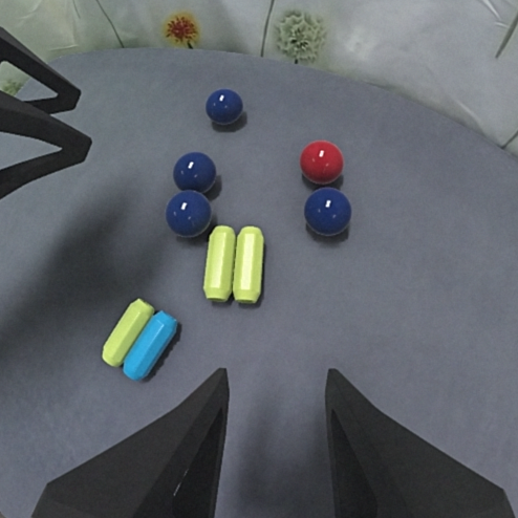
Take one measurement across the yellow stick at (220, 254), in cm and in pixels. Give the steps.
True size ≈ 5.2 cm
Endpoints: (216, 300), (223, 226)
Size in the image = √((223 - 216)² + (300 - 226)²) = 74 px
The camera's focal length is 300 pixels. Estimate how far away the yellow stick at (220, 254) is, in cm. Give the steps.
Distance from the camera = focal length × true size / size in the image = 300 × 5.2 / 74 = 21.1 cm
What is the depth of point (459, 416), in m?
0.181
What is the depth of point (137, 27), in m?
0.303
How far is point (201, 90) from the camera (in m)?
0.260
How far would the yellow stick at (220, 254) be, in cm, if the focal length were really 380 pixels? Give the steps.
Distance from the camera = focal length × true size / size in the image = 380 × 5.2 / 74 = 26.7 cm
